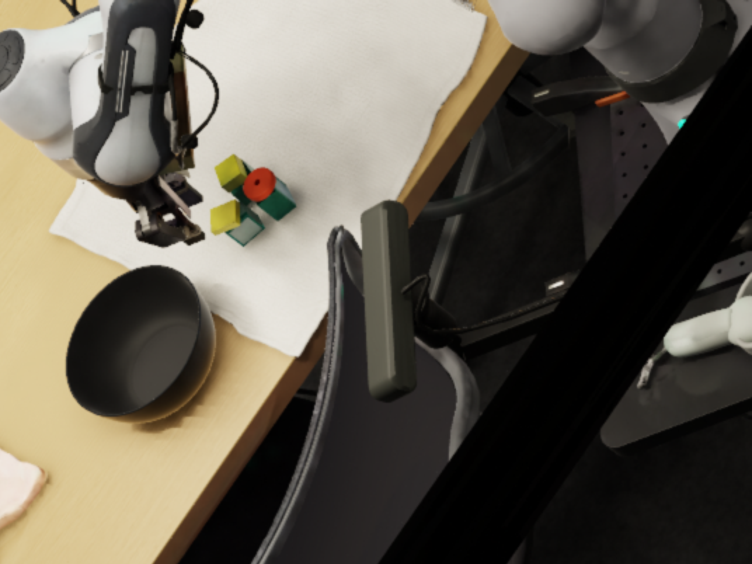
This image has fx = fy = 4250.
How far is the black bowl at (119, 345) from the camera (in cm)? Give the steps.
True size ≈ 16.9 cm
Edges: (82, 407), (198, 291)
Apparent size = √((198 - 82)² + (407 - 291)²) = 164 px
Distance from the camera = focal length × true size / apparent size = 4250 × 16.9 / 164 = 438.0 cm
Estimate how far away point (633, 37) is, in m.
4.009
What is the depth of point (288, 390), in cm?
432.0
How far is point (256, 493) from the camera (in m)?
4.564
